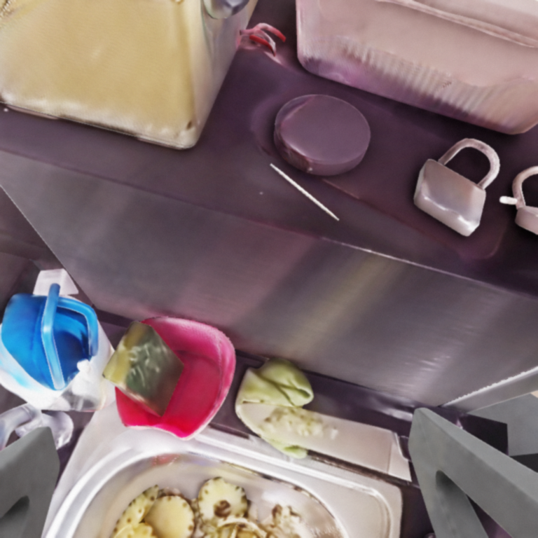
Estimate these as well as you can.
(1) What direction, left or right, puts the gripper in line with the green sponge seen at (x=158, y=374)?
Solution: left
(2) Robot self-check: advance 20 cm in gripper direction; still short of the red sponge holder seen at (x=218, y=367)? Answer yes or no.
Solution: Yes
(3) The round flat disc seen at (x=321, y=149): does the gripper go up or down in its camera picture to point straight at it?
Solution: up
(4) In which direction and by how much should the end effector translate sideways to align with the green cloth seen at (x=286, y=391), in centimeters? Number only. Use signs: + is right.
Solution: 5.2
(5) left or right to line up w/ the red sponge holder?
Solution: left
